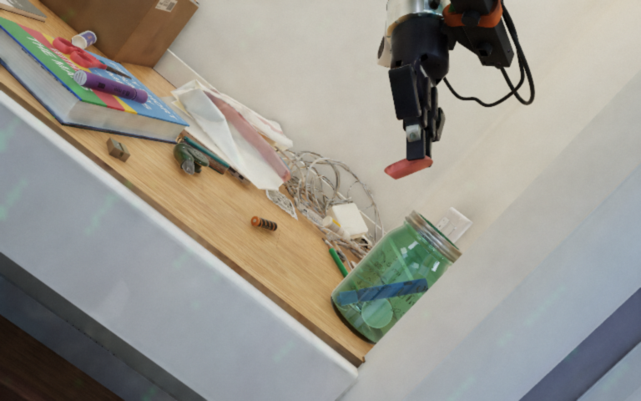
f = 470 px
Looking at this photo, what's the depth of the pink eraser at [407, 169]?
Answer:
0.561 metres
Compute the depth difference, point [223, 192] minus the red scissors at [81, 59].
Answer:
0.121 metres
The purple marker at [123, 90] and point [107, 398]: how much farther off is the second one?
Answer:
0.632 metres
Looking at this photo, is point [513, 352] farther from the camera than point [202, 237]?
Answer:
no
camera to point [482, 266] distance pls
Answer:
0.483 metres
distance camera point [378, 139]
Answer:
1.107 metres
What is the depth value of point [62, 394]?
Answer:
1.126 metres
